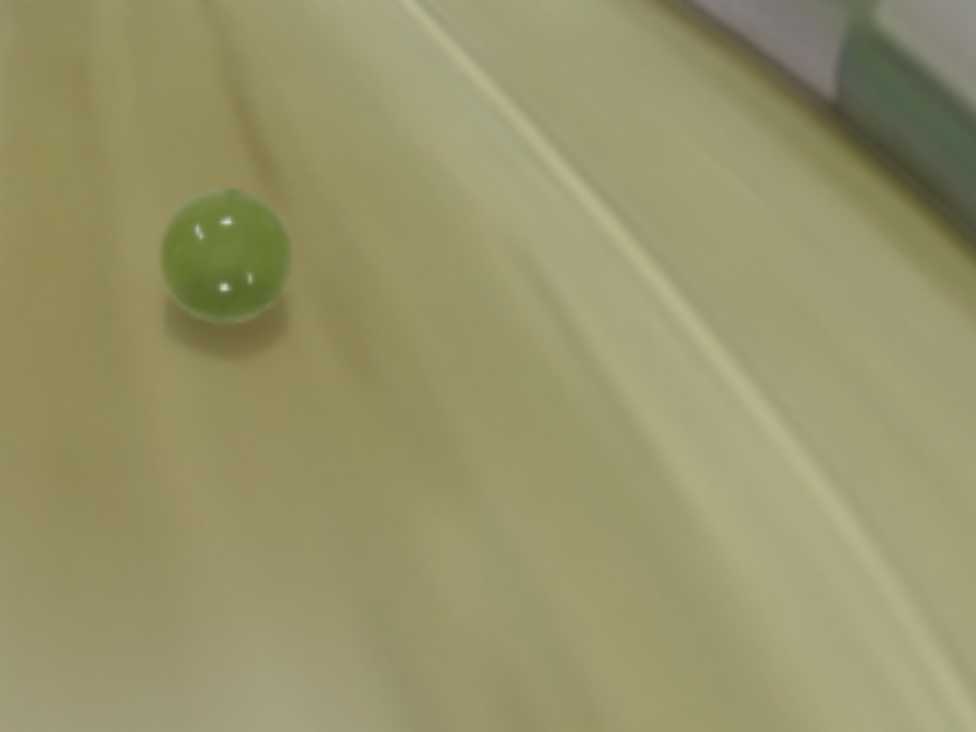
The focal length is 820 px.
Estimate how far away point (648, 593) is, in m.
0.069
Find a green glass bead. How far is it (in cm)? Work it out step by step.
Location: (246, 260)
Endpoints: (178, 208), (272, 302)
Apparent size = sqrt((272 - 178)^2 + (302 - 208)^2) = 133 px
True size ≈ 1.4 cm
Distance = focal length * true size / apparent size = 820 * 1.4 / 133 = 8.6 cm
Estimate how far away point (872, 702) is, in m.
0.061
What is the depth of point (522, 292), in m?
0.101
